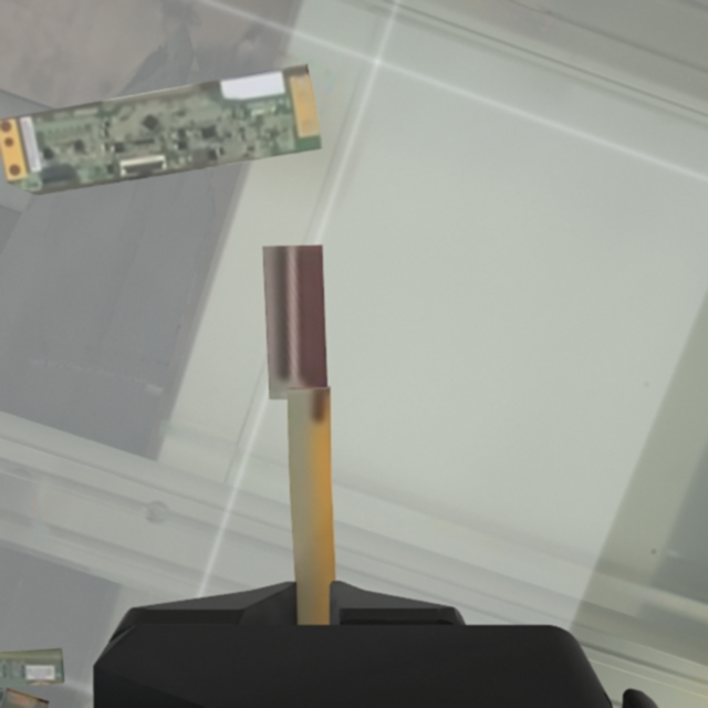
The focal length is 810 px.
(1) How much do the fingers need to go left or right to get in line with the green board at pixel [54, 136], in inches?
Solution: Something like 5.5 inches to the left.
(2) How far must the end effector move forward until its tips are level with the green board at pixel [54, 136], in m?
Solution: About 0.225 metres, forward only.
